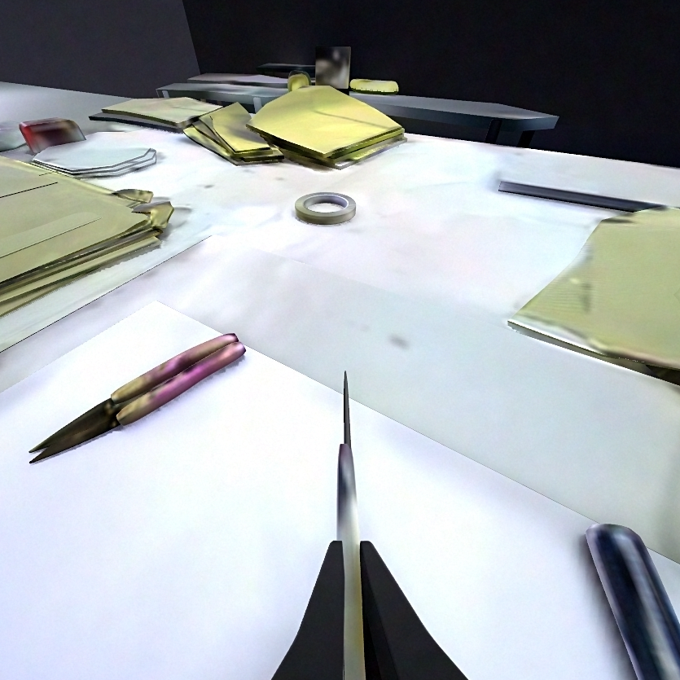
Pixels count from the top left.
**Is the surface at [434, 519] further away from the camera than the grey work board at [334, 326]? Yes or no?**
No.

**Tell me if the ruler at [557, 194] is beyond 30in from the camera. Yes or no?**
No.

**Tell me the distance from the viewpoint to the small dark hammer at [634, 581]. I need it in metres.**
Somewhere near 0.095m.

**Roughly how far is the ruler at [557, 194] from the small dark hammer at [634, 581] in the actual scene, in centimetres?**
Roughly 53.2cm.

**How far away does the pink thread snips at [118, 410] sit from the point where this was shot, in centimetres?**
Its depth is about 13.9cm.

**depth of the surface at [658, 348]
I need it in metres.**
About 0.193m from the camera.

